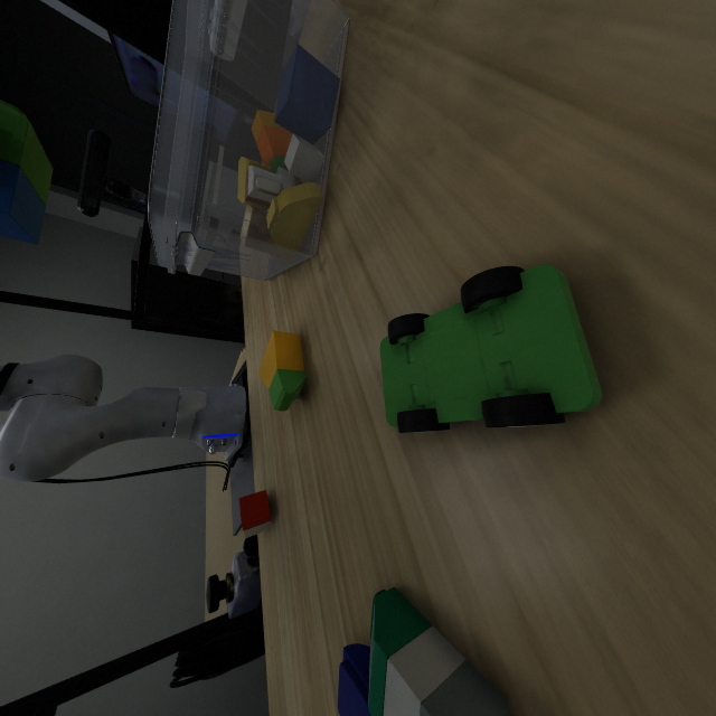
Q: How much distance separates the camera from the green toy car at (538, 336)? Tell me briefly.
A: Estimated at 95 millimetres.
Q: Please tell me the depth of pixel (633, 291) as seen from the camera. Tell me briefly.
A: It's 93 millimetres away.
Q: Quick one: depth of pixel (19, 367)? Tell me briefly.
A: Roughly 479 millimetres.
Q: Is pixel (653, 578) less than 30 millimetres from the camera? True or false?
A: False.
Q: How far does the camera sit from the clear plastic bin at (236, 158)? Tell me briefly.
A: Close to 242 millimetres.
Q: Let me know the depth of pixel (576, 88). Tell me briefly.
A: Approximately 114 millimetres.
